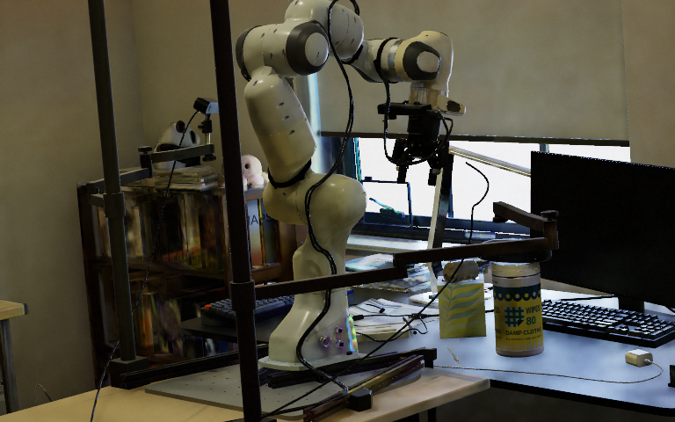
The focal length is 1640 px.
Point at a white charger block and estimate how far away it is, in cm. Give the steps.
Pixel: (639, 357)
Edge pixels: (625, 358), (653, 358)
Span in pixels = 653 - 625 = 28 px
True span ≈ 5.9 cm
Distance from the camera = focal length * true span / span in pixels = 1640 * 5.9 / 28 = 345.6 cm
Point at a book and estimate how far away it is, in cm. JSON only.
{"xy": [174, 186], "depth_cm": 510.1}
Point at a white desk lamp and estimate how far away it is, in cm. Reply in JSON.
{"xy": [439, 232], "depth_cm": 431.5}
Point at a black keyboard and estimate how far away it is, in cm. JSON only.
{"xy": [575, 322], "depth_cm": 380.2}
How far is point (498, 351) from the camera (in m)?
3.655
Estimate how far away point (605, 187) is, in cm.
379.1
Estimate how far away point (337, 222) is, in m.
3.392
